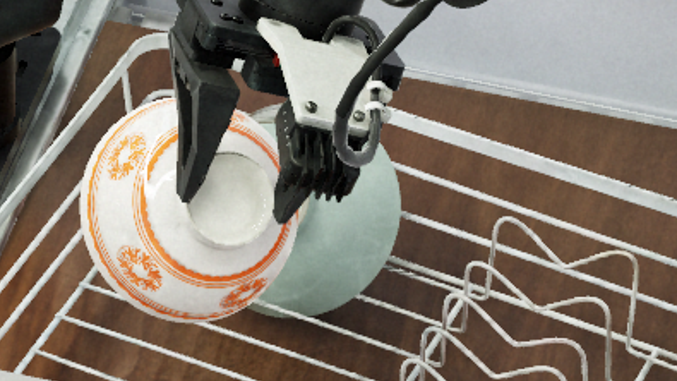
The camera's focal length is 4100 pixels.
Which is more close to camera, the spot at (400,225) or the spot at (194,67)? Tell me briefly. The spot at (194,67), it seems.
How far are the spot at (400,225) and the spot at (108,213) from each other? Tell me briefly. approx 0.36 m
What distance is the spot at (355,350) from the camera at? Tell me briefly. It's about 2.27 m away.
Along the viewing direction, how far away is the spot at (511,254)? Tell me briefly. About 2.26 m.
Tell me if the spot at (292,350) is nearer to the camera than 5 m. yes
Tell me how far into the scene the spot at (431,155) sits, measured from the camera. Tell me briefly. 2.41 m from the camera.
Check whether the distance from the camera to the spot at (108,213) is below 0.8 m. no
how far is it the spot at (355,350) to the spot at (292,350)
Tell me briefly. Somewhere around 0.04 m.
